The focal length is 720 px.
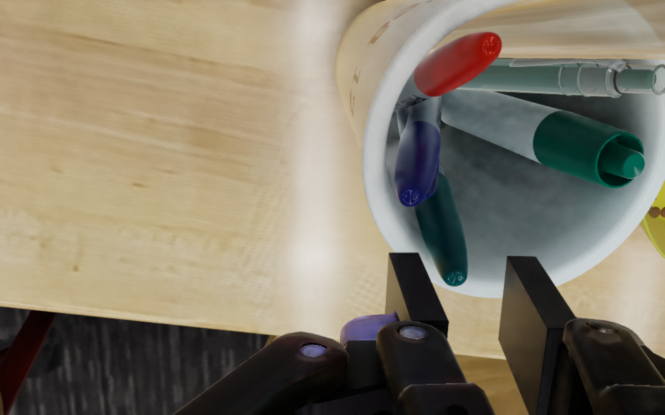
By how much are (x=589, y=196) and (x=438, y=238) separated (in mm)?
62

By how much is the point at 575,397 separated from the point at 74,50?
243 mm

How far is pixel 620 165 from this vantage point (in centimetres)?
19.7

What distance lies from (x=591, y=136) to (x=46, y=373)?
1402 mm

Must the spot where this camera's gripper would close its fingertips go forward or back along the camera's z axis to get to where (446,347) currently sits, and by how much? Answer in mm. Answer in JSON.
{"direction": "back", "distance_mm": 51}

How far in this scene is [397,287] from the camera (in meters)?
0.151

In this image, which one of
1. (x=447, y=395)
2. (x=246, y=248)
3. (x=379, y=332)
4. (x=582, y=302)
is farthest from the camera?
(x=582, y=302)

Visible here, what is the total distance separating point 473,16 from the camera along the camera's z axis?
0.596 feet

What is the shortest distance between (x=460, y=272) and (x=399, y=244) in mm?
24

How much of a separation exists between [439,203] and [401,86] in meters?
0.039

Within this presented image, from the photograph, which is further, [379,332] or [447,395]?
[379,332]

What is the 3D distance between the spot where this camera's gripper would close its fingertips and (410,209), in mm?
62

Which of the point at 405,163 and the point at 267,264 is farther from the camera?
the point at 267,264

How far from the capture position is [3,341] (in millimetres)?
1367

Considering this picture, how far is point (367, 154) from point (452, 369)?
8.6 cm

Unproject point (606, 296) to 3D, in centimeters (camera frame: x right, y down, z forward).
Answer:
(14.7, 4.8, 38.6)

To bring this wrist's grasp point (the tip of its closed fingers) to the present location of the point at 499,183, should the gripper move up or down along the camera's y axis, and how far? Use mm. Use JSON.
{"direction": "up", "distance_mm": 29}

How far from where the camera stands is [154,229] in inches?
12.84

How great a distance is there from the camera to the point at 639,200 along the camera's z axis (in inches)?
8.26

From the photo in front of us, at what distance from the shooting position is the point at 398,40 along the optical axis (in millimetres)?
206

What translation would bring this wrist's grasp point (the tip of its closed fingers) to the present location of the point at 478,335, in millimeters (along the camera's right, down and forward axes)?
(48, 47, 209)

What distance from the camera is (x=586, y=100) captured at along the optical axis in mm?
231

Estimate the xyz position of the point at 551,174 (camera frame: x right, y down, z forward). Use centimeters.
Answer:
(7.4, -1.1, 24.3)

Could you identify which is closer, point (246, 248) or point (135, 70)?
point (135, 70)

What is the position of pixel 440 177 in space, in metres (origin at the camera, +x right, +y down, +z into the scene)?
(0.033, -0.009, 0.222)

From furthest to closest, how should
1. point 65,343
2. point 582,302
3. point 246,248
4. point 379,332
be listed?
point 65,343
point 582,302
point 246,248
point 379,332

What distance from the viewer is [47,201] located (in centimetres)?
31.3
